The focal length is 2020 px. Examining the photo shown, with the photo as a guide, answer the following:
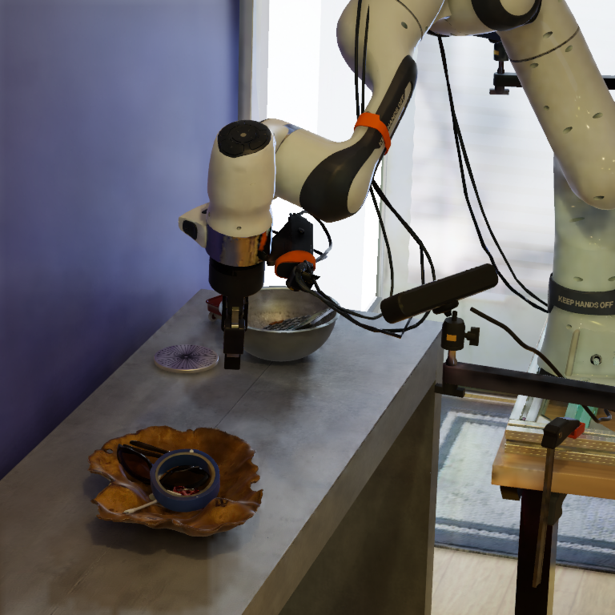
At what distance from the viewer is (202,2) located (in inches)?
137.57

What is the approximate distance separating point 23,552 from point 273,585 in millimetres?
332

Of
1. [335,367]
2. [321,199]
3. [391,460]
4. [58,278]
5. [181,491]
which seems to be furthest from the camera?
[391,460]

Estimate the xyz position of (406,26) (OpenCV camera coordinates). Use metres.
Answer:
(0.132, -0.377, 2.706)

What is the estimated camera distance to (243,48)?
371.9 centimetres

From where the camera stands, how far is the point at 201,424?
3041 millimetres

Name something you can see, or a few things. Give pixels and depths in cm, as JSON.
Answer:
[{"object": "blue masking tape", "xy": [211, 492], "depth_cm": 274.5}, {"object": "black sunglasses", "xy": [140, 464], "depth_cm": 279.6}]

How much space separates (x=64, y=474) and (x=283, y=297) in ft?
2.066

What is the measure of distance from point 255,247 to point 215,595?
1.472 ft

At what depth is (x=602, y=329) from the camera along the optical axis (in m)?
3.014

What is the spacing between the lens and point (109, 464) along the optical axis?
2818mm

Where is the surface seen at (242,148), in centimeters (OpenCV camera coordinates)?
(-8.2, -20.0, 254.4)

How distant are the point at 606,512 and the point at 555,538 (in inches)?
47.31

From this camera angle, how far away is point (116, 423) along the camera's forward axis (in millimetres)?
3038

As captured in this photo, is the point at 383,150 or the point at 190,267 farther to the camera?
the point at 190,267

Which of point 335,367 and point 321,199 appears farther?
point 335,367

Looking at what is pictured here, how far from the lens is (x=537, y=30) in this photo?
2.852 metres

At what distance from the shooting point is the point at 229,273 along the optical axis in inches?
104.11
